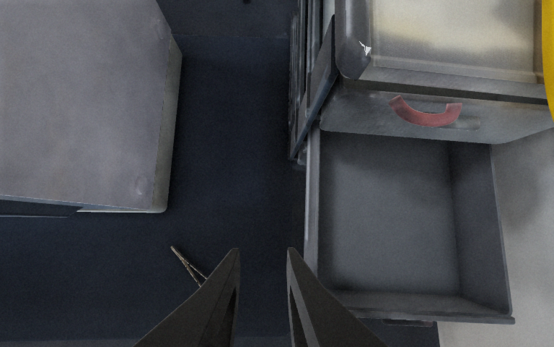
1. From the camera's point of view, is the tweezers at (184, 261) more than 19 in away?
no
2. What's the z-distance of the point at (363, 106) from the camera?
4.6 in
3. So how far away from us is the point at (478, 115) in this picture?
4.6 in
4. Which one is deeper in the image, the point at (283, 340) or the point at (94, 65)?
the point at (283, 340)
5. What is the distance between the point at (478, 115) and the tweezers at (184, 261), measured point to point?
9.2 in
6. Which is further into the scene, the point at (521, 306) or the point at (237, 45)?
the point at (237, 45)
7. If I'm looking through this camera, how far away is the point at (278, 190)?
9.4 in
